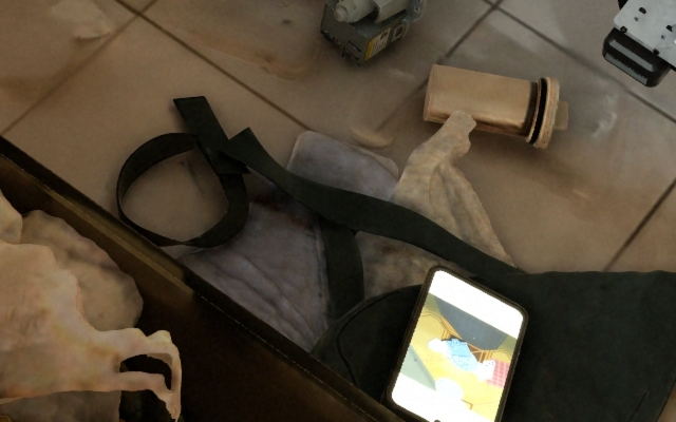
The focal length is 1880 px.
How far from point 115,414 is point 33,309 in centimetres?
13.8

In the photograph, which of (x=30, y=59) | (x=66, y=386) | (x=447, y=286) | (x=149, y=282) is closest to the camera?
(x=66, y=386)

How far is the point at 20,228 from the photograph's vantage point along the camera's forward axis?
108.2cm

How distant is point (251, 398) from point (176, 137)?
0.312 m

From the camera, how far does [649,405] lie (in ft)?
4.203

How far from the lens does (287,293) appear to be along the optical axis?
4.223ft

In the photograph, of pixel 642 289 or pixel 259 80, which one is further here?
pixel 259 80

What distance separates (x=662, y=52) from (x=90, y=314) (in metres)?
0.374

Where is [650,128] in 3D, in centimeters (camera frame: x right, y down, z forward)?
(24.3, -6.5, 146.3)

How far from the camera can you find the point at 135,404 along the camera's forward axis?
1.141m

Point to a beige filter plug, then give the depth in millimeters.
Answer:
(501, 115), 1400 millimeters

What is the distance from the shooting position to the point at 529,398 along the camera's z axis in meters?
1.239

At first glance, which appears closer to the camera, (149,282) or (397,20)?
(149,282)

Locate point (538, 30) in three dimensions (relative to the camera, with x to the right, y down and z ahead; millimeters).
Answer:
(160, -145, 1503)

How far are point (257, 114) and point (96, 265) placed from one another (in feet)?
1.113

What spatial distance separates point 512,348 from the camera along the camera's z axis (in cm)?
126.0

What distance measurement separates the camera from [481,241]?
134.5cm

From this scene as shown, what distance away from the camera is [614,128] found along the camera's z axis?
4.781ft
